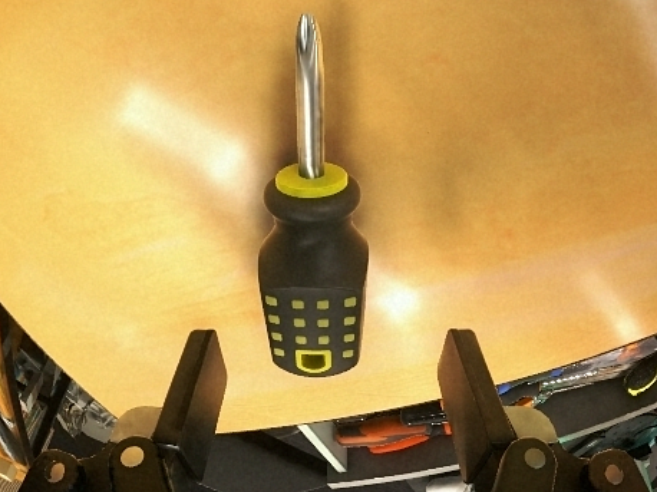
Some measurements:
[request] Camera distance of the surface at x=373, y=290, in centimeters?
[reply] 13.2 centimeters
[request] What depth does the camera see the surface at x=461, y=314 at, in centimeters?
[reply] 13.9 centimeters
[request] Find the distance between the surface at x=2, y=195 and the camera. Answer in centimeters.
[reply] 11.0 centimeters
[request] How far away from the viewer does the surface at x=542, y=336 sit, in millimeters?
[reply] 146 millimeters
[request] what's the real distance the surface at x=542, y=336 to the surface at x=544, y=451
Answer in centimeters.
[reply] 9.7 centimeters
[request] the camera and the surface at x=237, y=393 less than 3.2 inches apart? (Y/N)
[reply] N
